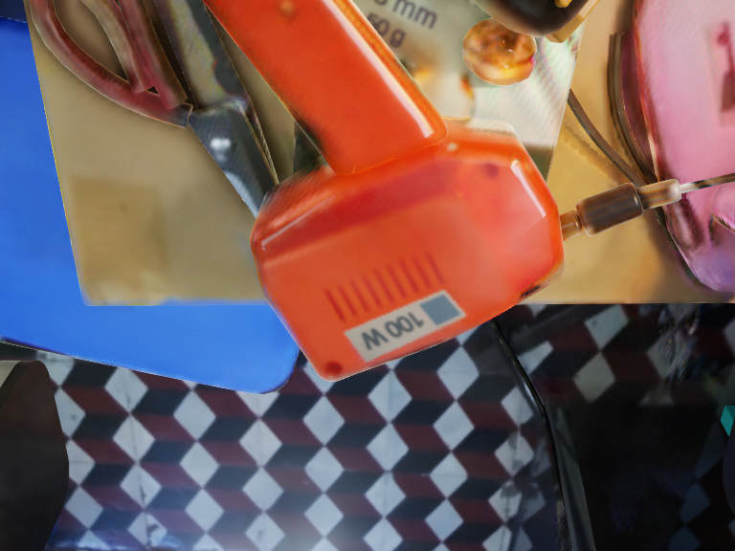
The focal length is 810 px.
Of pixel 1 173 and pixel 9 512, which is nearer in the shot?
pixel 9 512

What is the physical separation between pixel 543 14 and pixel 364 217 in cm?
9.0

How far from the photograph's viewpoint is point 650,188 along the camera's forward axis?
295 millimetres

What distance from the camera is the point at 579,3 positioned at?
9.79 inches

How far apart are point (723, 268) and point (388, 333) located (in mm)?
191

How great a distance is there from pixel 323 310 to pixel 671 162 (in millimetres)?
181

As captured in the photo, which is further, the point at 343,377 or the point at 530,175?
the point at 343,377

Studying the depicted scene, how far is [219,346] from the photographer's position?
63.9cm

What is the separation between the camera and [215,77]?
0.370 m

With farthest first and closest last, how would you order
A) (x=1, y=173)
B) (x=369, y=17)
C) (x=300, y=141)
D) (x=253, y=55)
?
(x=1, y=173) > (x=300, y=141) > (x=369, y=17) > (x=253, y=55)

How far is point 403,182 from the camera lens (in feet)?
0.932

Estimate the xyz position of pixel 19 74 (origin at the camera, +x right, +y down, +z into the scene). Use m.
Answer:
(-0.231, -0.134, 0.539)

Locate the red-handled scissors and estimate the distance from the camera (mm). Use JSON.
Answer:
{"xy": [210, 62], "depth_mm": 367}

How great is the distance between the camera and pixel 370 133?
0.920ft

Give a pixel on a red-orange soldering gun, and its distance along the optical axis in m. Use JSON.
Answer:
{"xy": [397, 259], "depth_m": 0.290}

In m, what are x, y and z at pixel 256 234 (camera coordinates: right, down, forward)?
(-0.040, -0.015, 0.292)

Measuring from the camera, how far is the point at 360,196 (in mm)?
285

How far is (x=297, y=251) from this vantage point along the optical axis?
290mm

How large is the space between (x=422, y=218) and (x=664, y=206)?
6.31 inches
